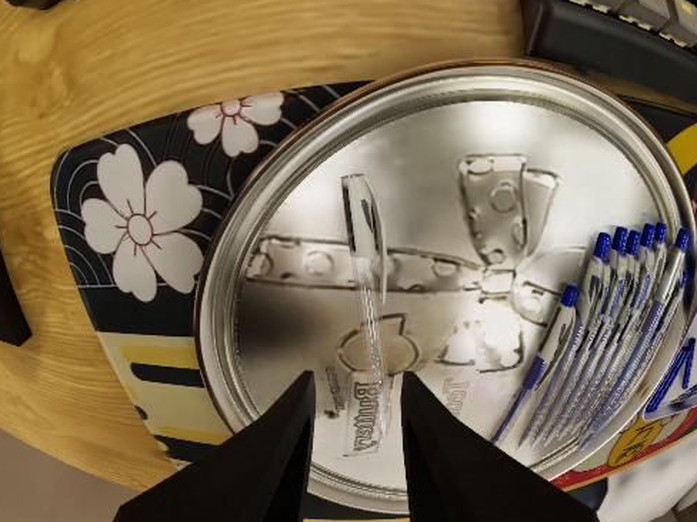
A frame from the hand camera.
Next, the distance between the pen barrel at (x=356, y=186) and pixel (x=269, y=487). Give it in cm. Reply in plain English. I'd say 8.7 centimeters.
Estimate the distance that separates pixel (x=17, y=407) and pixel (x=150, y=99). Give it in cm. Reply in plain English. That's roughly 38.8 centimeters.
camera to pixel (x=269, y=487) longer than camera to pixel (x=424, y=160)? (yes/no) no
